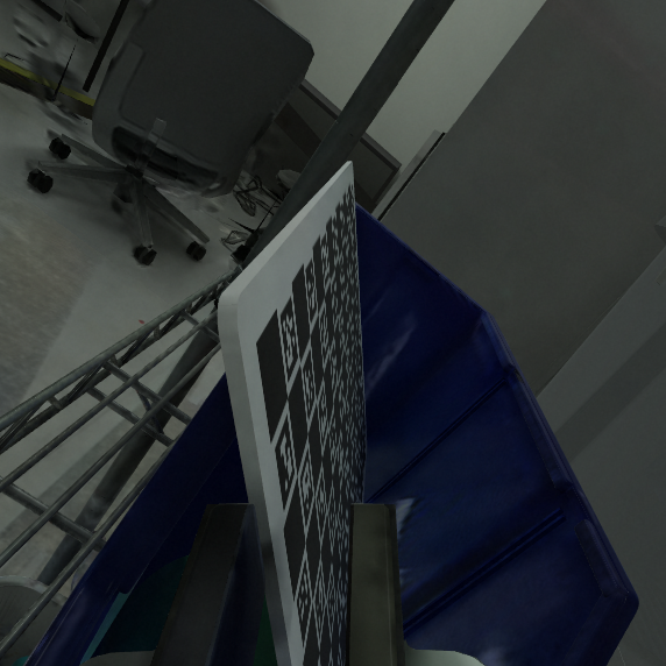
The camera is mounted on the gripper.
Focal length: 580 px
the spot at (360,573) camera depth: 3.0 inches.
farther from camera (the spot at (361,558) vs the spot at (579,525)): The spot at (579,525).
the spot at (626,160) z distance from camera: 42.9 inches.
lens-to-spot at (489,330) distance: 15.2 inches.
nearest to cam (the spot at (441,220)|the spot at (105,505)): The spot at (105,505).
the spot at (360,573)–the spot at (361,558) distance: 0.1 inches.
